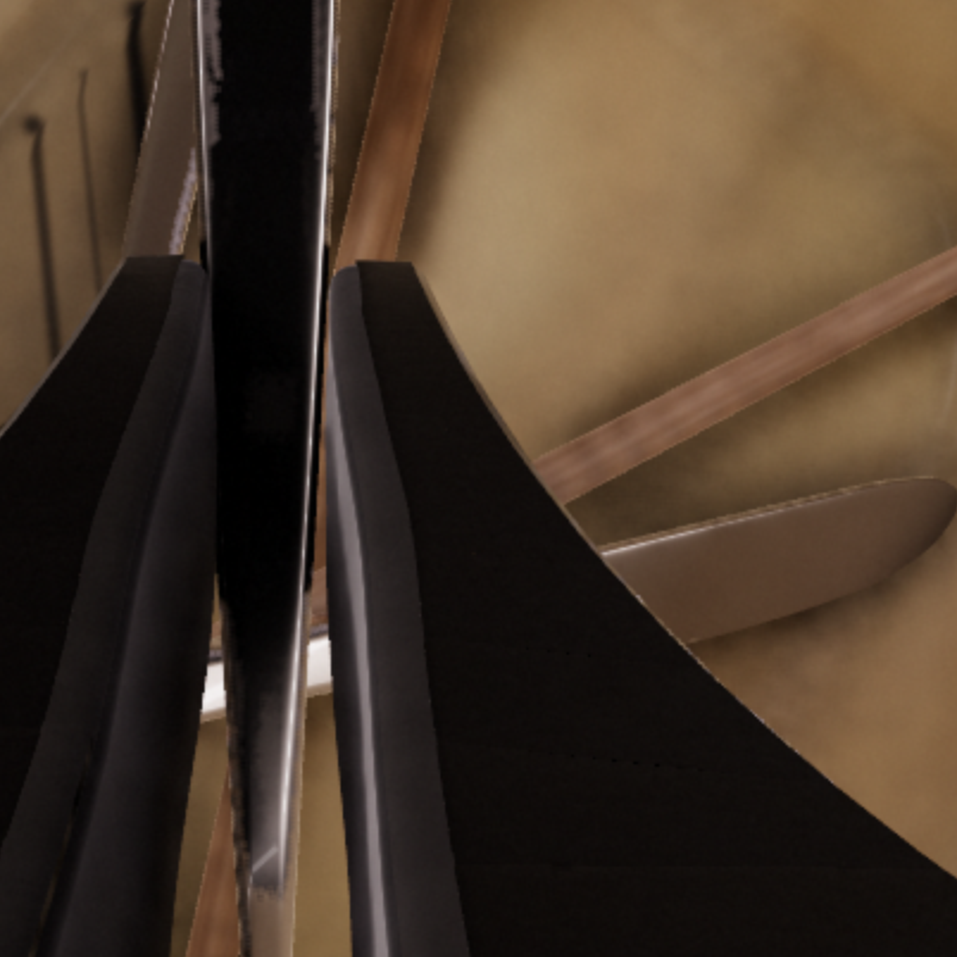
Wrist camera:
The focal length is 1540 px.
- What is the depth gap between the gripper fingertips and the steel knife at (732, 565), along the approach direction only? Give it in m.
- 0.07 m.
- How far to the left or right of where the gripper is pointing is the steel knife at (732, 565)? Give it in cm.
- Right 6 cm.
